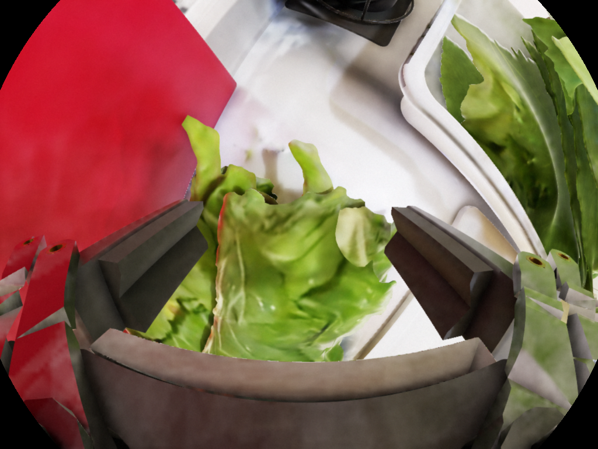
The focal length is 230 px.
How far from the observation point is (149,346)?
0.02 metres

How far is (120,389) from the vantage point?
0.53 inches

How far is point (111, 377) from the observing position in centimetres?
1.4

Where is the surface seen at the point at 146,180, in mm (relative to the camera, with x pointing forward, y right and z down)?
(116, -94, -27)

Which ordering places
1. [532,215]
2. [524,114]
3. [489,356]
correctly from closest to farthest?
[489,356] → [524,114] → [532,215]

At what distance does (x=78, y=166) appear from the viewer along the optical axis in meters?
0.06

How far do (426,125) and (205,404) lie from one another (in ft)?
0.59

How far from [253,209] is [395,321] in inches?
6.67

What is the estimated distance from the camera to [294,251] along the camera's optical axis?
0.329 feet

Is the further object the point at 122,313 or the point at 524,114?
the point at 524,114

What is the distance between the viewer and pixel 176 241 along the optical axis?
73 mm

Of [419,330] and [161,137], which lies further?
[419,330]

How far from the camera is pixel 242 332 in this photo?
118mm

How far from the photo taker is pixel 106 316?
1.51 inches

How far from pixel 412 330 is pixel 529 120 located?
0.21m

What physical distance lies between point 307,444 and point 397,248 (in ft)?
0.28

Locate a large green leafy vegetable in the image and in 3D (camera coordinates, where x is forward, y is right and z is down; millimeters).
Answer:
(294, 254), at (101, -2, 13)

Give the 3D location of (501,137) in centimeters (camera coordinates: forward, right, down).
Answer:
(10.4, 14.1, -6.1)
